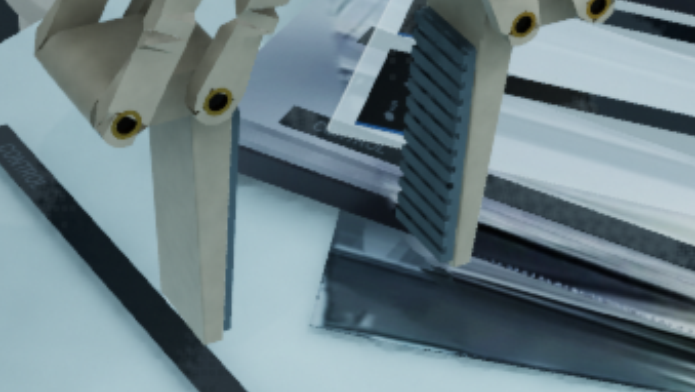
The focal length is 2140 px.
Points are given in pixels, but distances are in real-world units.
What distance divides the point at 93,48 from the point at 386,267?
18.5cm

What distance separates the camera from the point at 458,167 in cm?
44.6

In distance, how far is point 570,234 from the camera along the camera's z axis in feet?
1.848

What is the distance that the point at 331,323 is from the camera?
54.6cm

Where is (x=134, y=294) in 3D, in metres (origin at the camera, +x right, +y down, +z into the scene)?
(-0.054, 0.025, 0.548)

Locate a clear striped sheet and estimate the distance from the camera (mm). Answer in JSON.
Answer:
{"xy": [675, 150], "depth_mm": 598}

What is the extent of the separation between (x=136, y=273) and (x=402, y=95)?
0.327 ft

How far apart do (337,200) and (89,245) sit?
0.069 meters

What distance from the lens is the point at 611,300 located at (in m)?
0.562

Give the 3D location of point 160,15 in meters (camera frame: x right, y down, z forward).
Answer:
(-0.033, -0.032, 0.377)

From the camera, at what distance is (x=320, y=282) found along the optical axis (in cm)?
56.0

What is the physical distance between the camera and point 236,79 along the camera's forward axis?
15.51 inches

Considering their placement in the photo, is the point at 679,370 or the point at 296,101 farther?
the point at 296,101

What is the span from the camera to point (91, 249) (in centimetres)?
56.1

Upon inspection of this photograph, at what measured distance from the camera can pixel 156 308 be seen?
0.544 m

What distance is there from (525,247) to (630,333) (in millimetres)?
36
